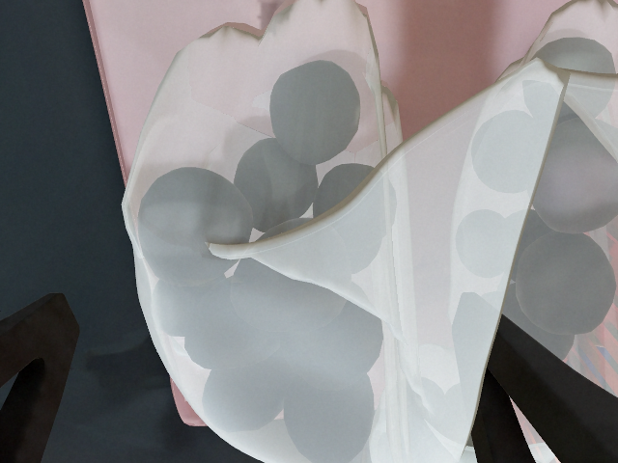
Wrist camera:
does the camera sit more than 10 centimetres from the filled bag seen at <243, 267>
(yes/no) No
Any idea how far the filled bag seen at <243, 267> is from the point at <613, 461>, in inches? 2.2 inches
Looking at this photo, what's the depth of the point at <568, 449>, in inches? 2.5 inches
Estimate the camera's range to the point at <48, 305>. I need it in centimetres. 9.9 centimetres
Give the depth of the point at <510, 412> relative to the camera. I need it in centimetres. 9.3 centimetres
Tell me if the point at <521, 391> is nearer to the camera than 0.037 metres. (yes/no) No
